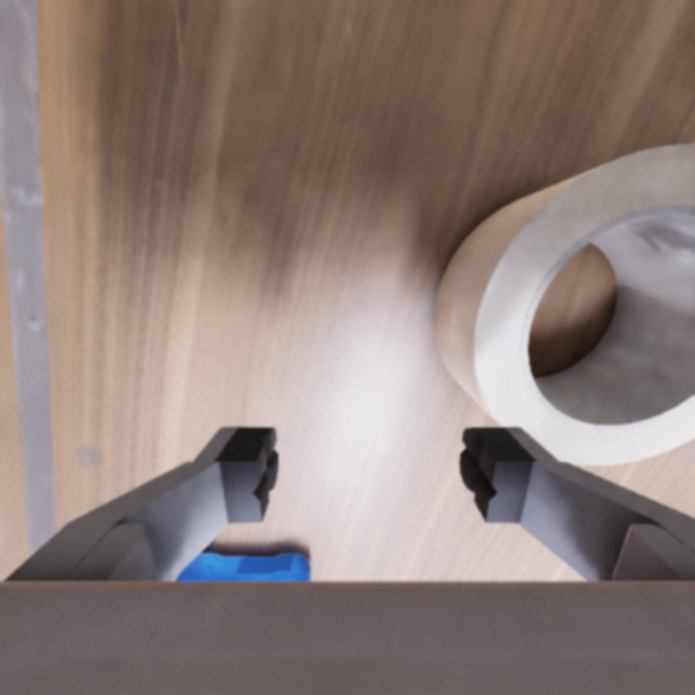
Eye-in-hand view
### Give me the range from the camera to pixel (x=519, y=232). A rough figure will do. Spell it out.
Nine centimetres.

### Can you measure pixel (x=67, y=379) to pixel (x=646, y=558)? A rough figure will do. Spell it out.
Twenty-four centimetres.

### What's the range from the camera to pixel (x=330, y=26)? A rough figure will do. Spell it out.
Eleven centimetres.

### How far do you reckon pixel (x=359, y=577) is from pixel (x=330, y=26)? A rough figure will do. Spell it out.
Thirty-two centimetres.

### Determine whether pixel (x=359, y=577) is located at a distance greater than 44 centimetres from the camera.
No.

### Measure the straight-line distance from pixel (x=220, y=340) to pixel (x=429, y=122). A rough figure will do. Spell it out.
Fifteen centimetres.

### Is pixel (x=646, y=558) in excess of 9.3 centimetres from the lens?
No.

